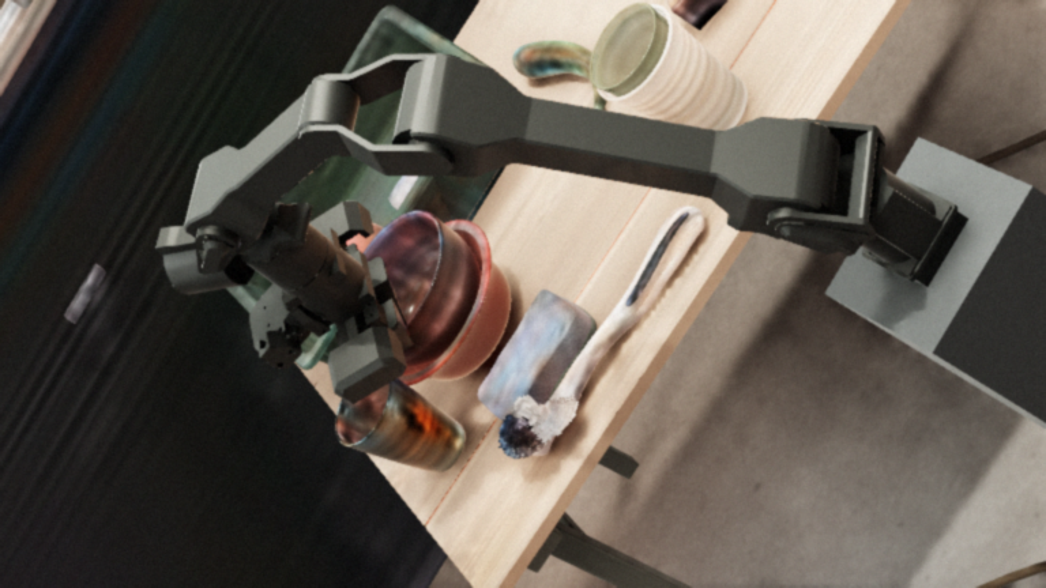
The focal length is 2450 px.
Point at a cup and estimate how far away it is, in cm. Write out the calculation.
Location: (631, 29)
Edge pixels: (601, 89), (654, 10)
Size in the image = √((654 − 601)² + (89 − 10)²) = 95 px
Actual size ≈ 7.8 cm
Depth = focal length × actual size ÷ size in the image = 2450 × 7.8 ÷ 95 = 201.2 cm
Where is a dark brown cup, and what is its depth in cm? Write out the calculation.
Location: (384, 433)
Edge pixels: (390, 460), (413, 389)
Size in the image = √((413 − 390)² + (460 − 389)²) = 75 px
Actual size ≈ 6.5 cm
Depth = focal length × actual size ÷ size in the image = 2450 × 6.5 ÷ 75 = 212.3 cm
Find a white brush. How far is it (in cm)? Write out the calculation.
Location: (531, 438)
Edge pixels: (509, 455), (699, 209)
Size in the image = √((699 − 509)² + (455 − 209)²) = 311 px
Actual size ≈ 25.8 cm
Depth = focal length × actual size ÷ size in the image = 2450 × 25.8 ÷ 311 = 203.2 cm
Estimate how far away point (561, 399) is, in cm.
202.9
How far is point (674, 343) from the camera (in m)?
2.01
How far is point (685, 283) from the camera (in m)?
2.02
